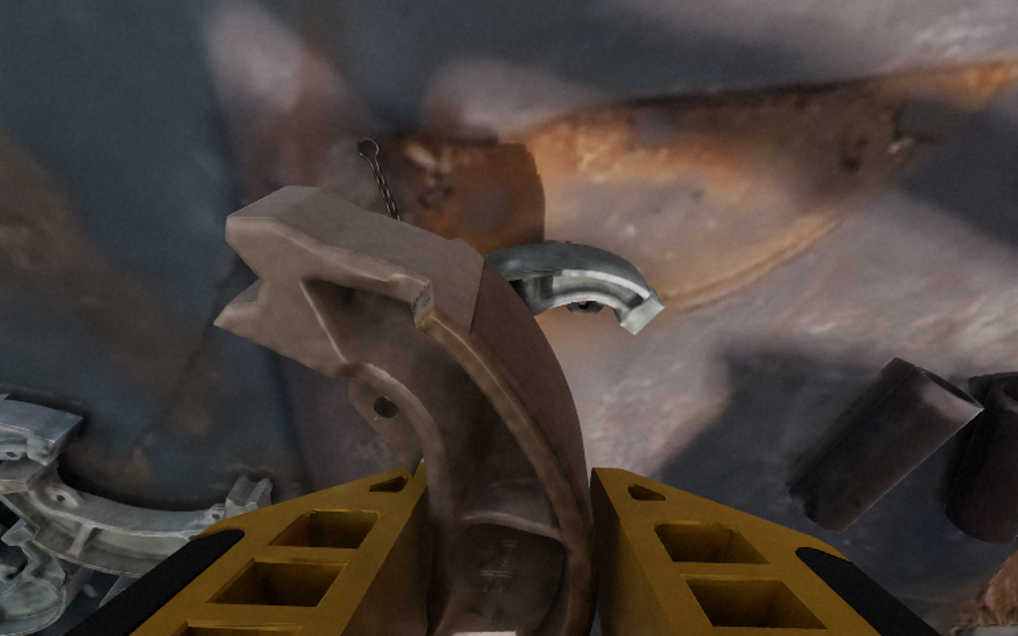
the dark tube at (896, 419) length:
8.5 centimeters.
greater camera distance (the dark tube at (896, 419), the grey brake shoe at (639, 305)):
The dark tube.
depth reading for the metal brake shoe at (41, 437):
21.4 centimeters.
sensor-to-brown brake shoe at (488, 505) distance:
7.4 centimeters.
